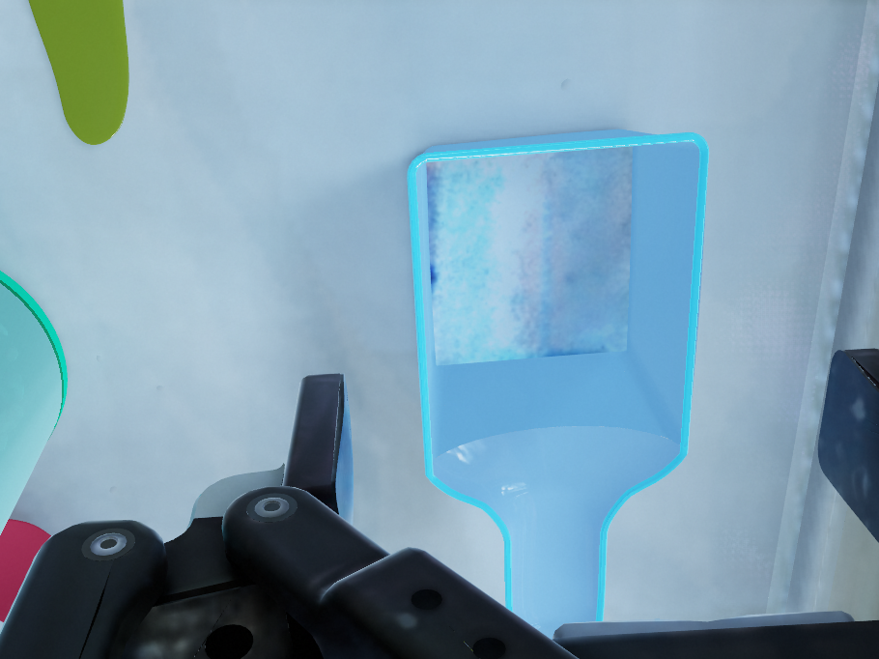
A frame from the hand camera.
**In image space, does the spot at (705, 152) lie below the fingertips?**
no

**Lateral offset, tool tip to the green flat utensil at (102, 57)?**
left: 95 millimeters

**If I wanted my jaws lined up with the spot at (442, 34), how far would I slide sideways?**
left: 18 millimeters

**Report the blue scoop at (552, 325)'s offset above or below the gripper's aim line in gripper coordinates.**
down: 19 millimeters

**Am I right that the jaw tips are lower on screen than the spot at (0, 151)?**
yes

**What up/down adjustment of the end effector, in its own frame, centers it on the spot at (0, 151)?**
up: 22 millimeters

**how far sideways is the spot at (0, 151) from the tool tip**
left: 123 millimeters

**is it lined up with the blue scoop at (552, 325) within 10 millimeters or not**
no

